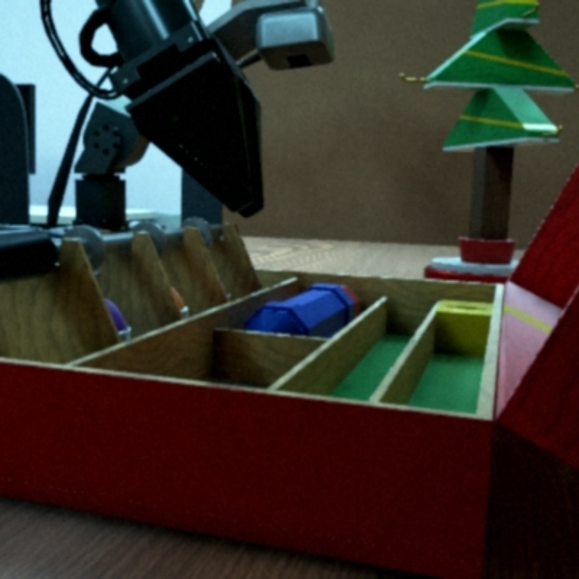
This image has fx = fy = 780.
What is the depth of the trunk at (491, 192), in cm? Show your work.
Physical size ≈ 3.4 cm
Edge pixels: (472, 191), (510, 194)
Apparent size = √((510 - 472)² + (194 - 191)²) = 38 px
Depth = focal length · physical size / apparent size = 780 · 3.4 / 38 = 69.8 cm
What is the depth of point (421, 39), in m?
1.390
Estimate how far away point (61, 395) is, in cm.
21.5
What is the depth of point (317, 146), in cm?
145.4
